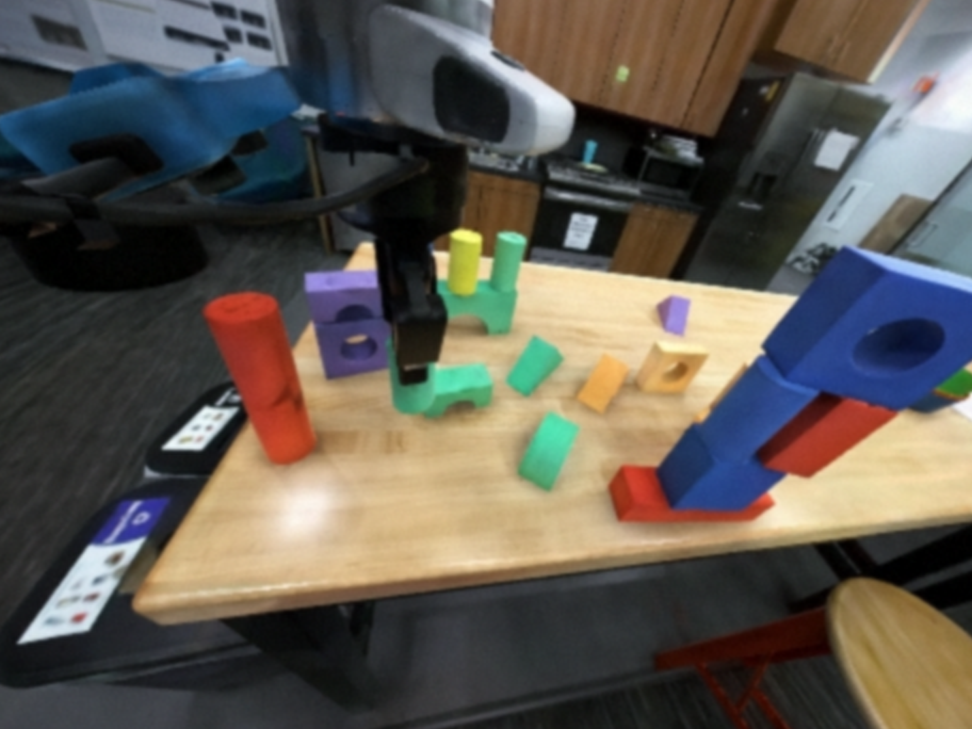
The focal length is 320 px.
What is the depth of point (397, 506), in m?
0.274
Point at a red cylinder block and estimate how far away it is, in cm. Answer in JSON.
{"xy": [258, 378], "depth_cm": 22.3}
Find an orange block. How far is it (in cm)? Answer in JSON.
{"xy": [683, 354], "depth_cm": 42.3}
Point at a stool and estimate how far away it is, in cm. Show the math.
Position in the image: (896, 632)
Edges: (863, 578), (863, 718)
Size in pixels = 718 - 578 = 140 px
Physical size ~ 22.7 cm
Distance from the camera = focal length * physical size / size in pixels = 320 * 22.7 / 140 = 51.9 cm
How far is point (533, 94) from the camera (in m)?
0.118
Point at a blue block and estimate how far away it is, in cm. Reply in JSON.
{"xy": [943, 305], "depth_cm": 15.8}
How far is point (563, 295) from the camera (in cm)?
64.9
